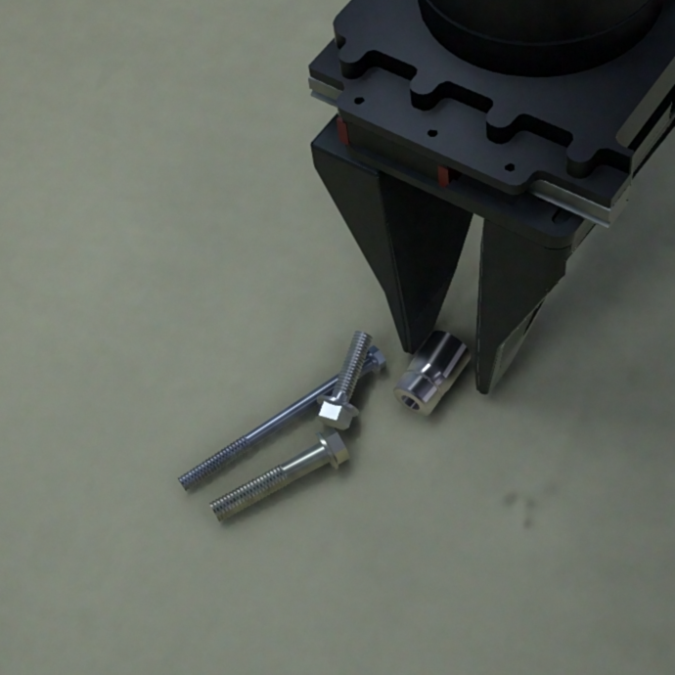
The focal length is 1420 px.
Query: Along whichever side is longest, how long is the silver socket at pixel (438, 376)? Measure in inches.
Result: 0.9 inches.
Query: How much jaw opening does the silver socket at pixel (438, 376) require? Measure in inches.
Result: 0.5 inches.
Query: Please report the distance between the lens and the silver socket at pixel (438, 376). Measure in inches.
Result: 15.1 inches.
